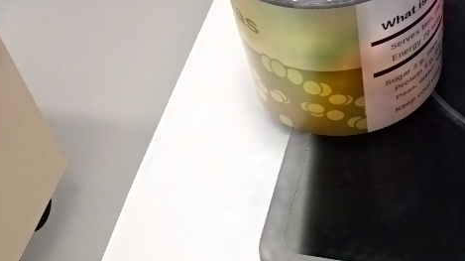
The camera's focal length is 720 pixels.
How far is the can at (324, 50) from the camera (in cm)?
20.8
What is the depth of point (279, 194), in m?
0.21
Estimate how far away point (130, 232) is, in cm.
22.1
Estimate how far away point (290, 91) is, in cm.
21.1
